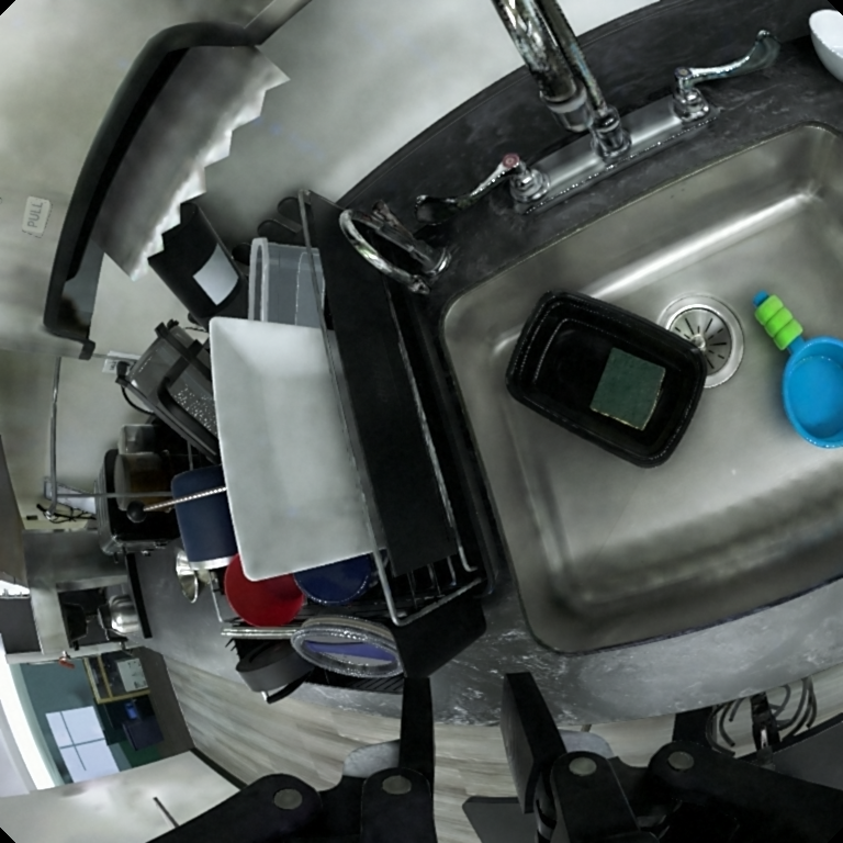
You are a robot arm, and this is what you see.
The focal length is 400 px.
Measure how far the faucet handle near (422, 210) sits above or below the gripper's centerline in the wrist view. Measure in centimeters.
28.3 centimetres up

For the gripper to line up with the faucet spout, what vertical move in the gripper's own frame is needed (centimeters)?
23.1 centimetres up

How far back from the lens is the clear round lid near (321, 634) (centimeters)?
24.4 centimetres

To line the hand up with the spot at pixel (483, 253), how far left or right, and how far up or down (centimeters)?
5.5 centimetres to the right, then 27.5 centimetres up

To center the black dish drying rack near (409, 521) on the gripper's axis, what sideways and vertical motion is required (centimeters)?
2.1 centimetres to the left, then 1.3 centimetres up

How far should I advance the hand so its fingertips are level with the faucet handle near (422, 210) (centimeters)?
23.1 centimetres

How far is the faucet spout from where the picture was taken (centimeters)?
13.7 centimetres

How do I reposition the tool tip sideways and up or down so it's aimed at the spot at pixel (547, 57) (centimeters)?
4.0 centimetres to the right, then 23.5 centimetres up

